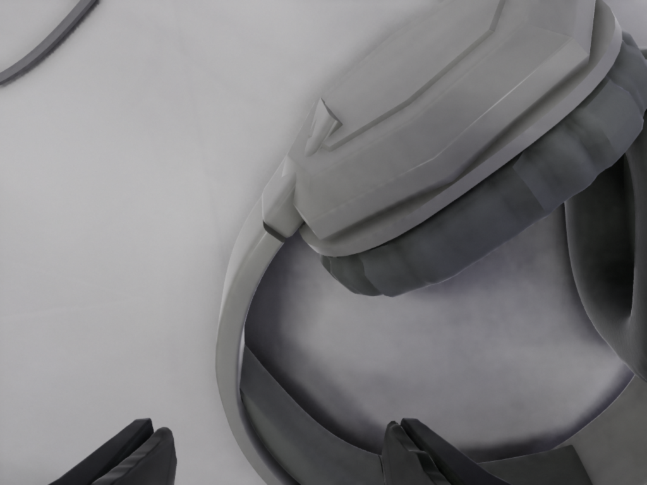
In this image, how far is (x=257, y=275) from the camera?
20.0 centimetres

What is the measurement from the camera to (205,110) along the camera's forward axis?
0.766 ft

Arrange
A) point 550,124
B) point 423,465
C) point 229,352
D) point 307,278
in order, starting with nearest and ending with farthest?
point 423,465
point 550,124
point 229,352
point 307,278

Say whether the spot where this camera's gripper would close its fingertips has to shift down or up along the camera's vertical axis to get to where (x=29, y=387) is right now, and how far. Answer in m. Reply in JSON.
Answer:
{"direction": "down", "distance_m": 0.022}

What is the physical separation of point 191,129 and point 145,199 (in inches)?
1.27

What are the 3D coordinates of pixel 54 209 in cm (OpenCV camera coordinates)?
(-10.1, -1.2, 24.0)

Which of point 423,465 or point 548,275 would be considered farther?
point 548,275

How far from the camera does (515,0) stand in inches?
6.47

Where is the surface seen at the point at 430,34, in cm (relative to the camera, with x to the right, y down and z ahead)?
(3.1, -6.1, 18.6)

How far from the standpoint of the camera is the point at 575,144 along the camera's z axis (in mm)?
154

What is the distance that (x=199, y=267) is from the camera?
0.250 meters

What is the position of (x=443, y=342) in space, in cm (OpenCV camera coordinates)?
(4.9, 4.1, 26.4)

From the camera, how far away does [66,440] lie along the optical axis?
10.53 inches

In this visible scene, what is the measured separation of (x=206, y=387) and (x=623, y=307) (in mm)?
162

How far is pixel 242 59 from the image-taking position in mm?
229

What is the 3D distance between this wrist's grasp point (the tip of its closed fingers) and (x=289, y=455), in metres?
0.103

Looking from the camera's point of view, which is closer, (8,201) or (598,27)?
(598,27)

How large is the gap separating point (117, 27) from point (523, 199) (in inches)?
5.98

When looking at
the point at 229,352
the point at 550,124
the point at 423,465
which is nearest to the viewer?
the point at 423,465

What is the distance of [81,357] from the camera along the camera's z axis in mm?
257

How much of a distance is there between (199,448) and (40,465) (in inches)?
2.66

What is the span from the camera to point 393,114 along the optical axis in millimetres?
167

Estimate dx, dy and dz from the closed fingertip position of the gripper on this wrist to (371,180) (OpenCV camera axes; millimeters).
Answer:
(22, -52, 26)

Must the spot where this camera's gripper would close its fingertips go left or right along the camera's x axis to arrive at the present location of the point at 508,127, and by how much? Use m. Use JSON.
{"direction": "right", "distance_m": 0.054}

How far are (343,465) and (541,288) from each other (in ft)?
0.347

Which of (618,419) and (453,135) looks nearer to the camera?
(453,135)

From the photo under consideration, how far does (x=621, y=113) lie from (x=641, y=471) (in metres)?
0.147
